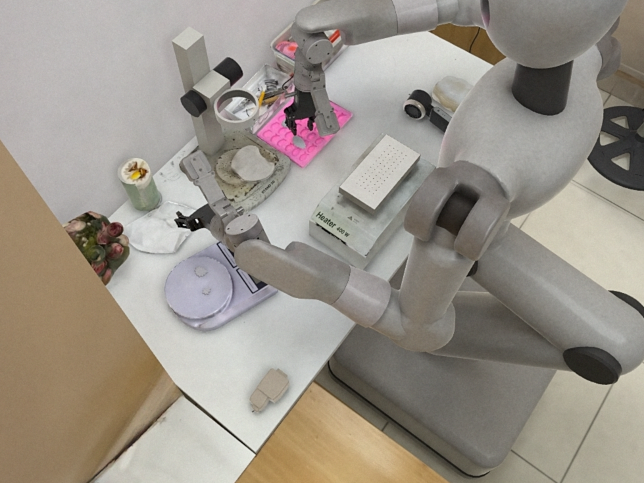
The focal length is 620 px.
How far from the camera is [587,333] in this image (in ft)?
4.02

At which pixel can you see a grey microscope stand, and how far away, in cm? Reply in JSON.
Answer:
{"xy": [189, 46], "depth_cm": 116.4}

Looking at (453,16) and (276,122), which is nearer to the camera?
(453,16)

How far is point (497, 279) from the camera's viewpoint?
4.128 ft

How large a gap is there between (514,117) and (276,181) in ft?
2.15

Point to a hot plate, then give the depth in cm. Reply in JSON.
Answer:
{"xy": [371, 217], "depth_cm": 130.2}

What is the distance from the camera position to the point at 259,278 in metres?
1.00

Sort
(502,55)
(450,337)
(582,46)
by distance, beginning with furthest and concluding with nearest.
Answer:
(502,55) > (450,337) > (582,46)

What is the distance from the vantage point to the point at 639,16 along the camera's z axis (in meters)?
2.29

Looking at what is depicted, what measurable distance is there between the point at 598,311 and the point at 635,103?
1679mm

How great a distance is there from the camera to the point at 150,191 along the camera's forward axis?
1.36 metres

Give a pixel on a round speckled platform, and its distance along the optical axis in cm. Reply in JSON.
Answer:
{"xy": [227, 158], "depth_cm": 145.8}

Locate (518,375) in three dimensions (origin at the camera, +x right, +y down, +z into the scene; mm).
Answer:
(550, 376, 1751)

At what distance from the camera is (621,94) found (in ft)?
8.41

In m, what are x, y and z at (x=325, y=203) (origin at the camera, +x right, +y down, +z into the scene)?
(0.008, -0.082, 1.316)

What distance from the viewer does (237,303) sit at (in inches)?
50.80

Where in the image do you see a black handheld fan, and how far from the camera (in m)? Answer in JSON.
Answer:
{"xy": [414, 109], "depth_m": 1.517}

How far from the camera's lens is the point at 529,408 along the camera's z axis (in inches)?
67.50

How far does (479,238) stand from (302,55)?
621 millimetres

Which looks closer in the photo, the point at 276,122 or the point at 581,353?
the point at 581,353

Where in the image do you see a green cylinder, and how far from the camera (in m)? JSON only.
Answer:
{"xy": [134, 187], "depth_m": 1.318}

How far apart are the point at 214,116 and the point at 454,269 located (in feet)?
2.07
